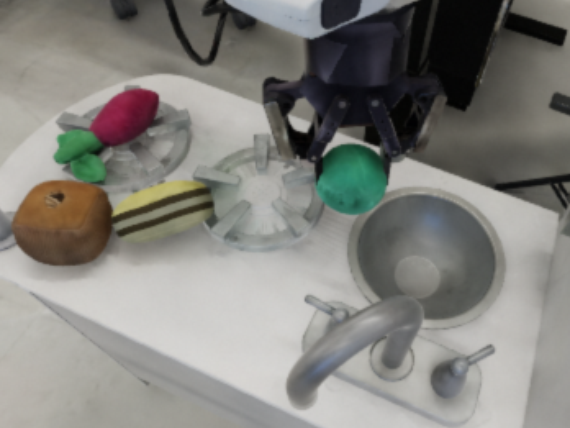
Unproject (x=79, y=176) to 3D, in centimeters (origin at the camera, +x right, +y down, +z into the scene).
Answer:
(-19.5, -3.8, 50.2)

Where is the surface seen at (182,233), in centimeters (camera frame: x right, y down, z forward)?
(-9.8, 1.9, 49.6)

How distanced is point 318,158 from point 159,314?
0.672 feet

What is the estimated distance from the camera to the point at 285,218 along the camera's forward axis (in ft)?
1.529

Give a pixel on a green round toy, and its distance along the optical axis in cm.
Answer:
(359, 186), 38.6 cm

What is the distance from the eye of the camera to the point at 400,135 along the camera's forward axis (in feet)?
1.249

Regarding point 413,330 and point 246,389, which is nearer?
point 413,330

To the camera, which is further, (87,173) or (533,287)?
(87,173)

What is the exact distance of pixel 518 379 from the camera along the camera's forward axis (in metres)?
0.386

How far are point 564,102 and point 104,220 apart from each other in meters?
1.187

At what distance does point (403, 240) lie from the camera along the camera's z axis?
526 millimetres

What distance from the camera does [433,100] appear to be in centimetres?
33.9

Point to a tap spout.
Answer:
(338, 341)

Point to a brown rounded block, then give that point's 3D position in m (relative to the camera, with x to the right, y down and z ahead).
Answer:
[76, 227], at (-0.175, 0.010, 0.448)

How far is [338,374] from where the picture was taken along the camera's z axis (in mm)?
397

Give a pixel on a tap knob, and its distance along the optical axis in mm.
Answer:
(446, 381), 351 mm

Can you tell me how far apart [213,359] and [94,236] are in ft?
0.513

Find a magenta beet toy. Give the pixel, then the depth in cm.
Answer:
(117, 117), 49.7 cm

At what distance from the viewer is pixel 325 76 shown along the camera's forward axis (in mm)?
311

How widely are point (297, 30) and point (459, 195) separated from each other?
1.092 ft

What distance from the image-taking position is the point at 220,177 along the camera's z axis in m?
0.500

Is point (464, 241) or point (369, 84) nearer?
point (369, 84)
